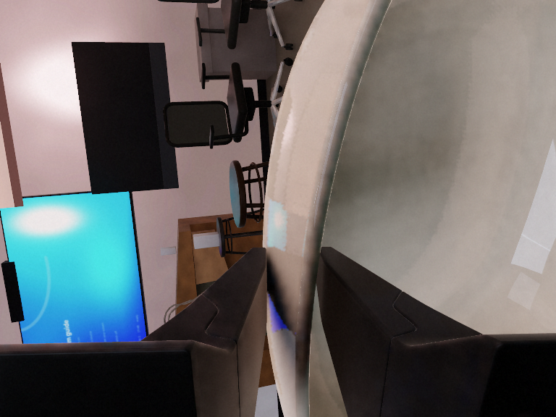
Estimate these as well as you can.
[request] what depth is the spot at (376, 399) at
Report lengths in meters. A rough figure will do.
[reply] 0.07
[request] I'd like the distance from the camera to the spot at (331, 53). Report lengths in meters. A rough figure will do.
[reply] 0.07
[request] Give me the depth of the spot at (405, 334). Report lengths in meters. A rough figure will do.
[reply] 0.06
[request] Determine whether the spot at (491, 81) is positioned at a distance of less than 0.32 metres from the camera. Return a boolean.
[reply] true
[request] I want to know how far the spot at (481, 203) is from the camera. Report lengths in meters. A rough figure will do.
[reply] 0.22
